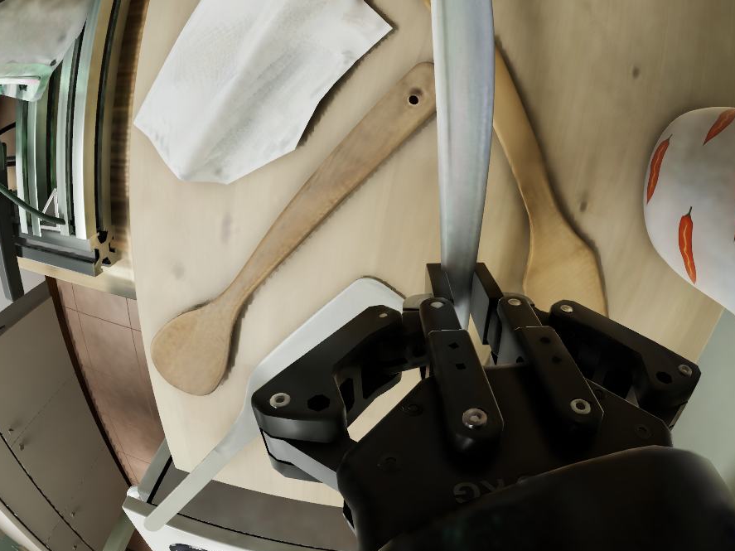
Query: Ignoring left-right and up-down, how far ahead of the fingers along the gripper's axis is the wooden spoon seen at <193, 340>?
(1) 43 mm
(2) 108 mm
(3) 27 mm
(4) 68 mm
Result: 4
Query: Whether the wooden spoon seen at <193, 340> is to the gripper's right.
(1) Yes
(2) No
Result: 2
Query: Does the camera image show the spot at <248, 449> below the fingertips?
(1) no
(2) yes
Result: 2
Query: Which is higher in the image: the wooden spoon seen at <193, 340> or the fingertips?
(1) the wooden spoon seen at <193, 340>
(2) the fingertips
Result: 2
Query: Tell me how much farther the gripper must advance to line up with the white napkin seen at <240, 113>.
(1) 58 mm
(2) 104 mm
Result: 1
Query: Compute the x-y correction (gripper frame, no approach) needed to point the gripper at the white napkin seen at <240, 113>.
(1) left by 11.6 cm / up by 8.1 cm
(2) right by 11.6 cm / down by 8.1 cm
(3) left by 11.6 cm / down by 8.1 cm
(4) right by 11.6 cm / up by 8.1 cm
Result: 1
